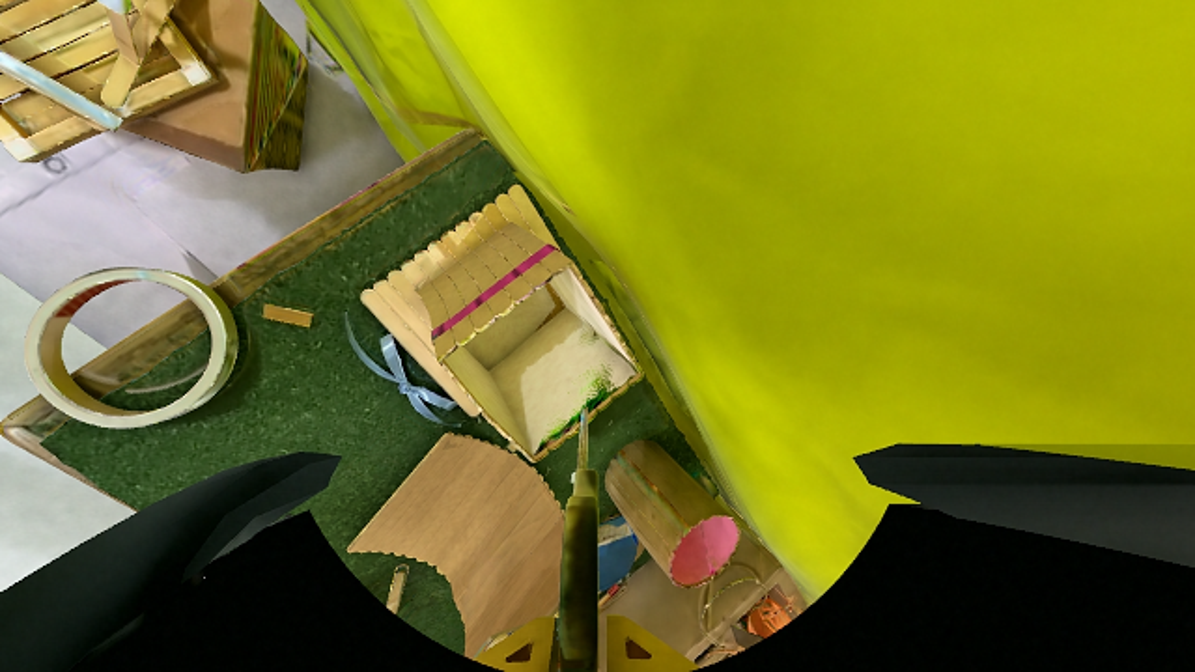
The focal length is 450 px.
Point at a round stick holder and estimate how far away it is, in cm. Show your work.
Position in the image: (669, 516)
Opposite edges: (640, 541), (698, 483)
Size in the image = √((698 - 640)² + (541 - 483)²) = 82 px
Physical size ≈ 6.3 cm
Depth = focal length × physical size / size in the image = 450 × 6.3 / 82 = 34.6 cm
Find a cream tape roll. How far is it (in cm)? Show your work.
Position in the image: (53, 385)
Opposite edges: (131, 267), (131, 427)
Size in the image = 427 - 267 = 160 px
Physical size ≈ 8.6 cm
Depth = focal length × physical size / size in the image = 450 × 8.6 / 160 = 24.2 cm
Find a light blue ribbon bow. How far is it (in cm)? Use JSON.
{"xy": [421, 392], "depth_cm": 31.3}
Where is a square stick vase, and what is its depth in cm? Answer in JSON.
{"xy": [520, 355], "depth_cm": 31.9}
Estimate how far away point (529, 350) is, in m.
0.318
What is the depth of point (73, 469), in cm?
26.0
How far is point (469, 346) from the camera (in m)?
0.310
